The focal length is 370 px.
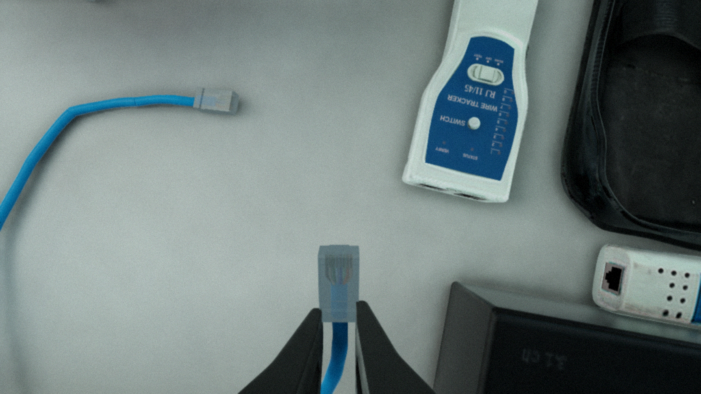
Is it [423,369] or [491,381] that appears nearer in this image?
[491,381]

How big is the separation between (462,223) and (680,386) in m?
0.115

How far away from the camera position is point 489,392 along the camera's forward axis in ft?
0.499

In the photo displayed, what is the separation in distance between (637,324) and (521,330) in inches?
2.82

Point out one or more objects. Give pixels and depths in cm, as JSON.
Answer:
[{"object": "clear connector", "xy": [340, 301], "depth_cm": 10.7}, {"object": "blue network cable", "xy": [33, 161], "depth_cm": 19.9}]

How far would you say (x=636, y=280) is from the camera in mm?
190

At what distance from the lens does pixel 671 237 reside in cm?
20.8

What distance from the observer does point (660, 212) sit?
0.210m

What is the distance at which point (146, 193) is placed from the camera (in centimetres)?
20.7

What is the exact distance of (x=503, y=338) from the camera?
0.153m

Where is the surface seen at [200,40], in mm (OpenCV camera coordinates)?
(-85, -90, 209)

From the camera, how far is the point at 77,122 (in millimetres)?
206

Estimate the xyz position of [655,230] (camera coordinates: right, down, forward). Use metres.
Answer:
(0.159, 0.017, 0.191)

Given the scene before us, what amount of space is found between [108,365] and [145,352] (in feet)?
0.070

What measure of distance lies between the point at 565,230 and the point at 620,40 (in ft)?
0.359

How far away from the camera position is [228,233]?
0.209m

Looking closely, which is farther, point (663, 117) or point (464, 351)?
point (663, 117)

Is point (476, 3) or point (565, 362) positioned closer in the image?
point (565, 362)
